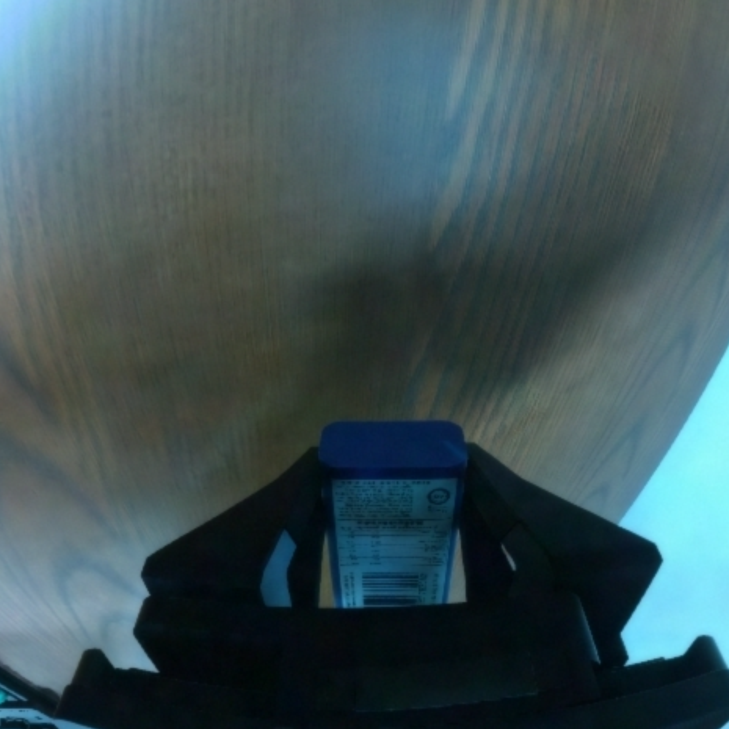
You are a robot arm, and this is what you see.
Operator: Is point <483, 388> less than 20 centimetres out from the lens? (yes/no)
Robot: no
Operator: Depth check: is point <670, 527> in front of point <538, 141> from the camera's point of view? (yes/no)
Robot: no
Operator: Which is farther away in this picture, the mint box at pixel <416, 522> or point <392, 690>?
Robot: the mint box at pixel <416, 522>
Operator: Estimate, in the real 3D scene, the distance from the mint box at pixel <416, 522> to point <392, 690>.
Robot: 8.1 centimetres
